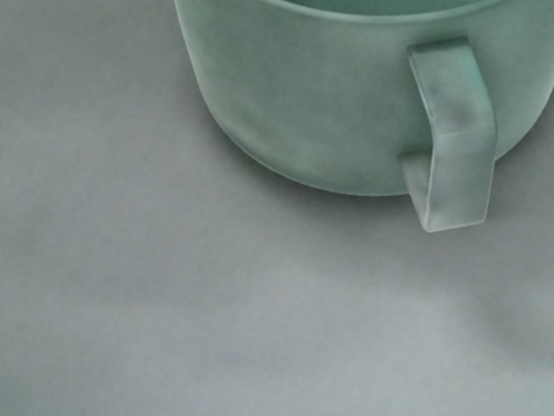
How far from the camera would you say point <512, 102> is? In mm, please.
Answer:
455 mm
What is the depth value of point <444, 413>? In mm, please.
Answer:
441 mm
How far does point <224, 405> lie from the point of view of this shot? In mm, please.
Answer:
444 mm
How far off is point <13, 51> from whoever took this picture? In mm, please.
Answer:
524 mm
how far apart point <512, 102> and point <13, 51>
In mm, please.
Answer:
167 mm
